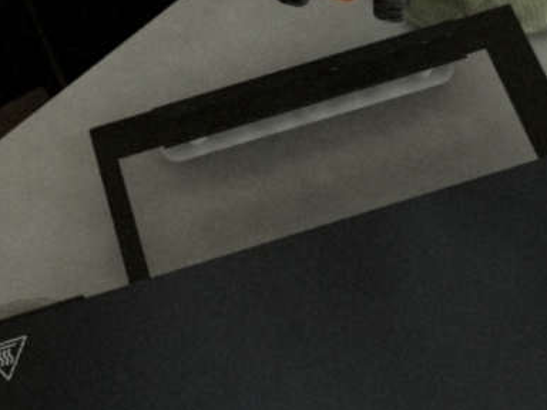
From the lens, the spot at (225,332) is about 0.365 m away.
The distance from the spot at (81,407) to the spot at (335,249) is 0.111 m.
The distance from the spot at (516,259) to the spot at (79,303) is 0.166 m.
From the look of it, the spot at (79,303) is 0.376 m from the camera.
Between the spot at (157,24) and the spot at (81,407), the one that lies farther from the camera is the spot at (157,24).
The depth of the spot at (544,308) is 0.359 m.
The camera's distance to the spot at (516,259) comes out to 0.370 m.
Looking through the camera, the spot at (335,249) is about 0.379 m away.
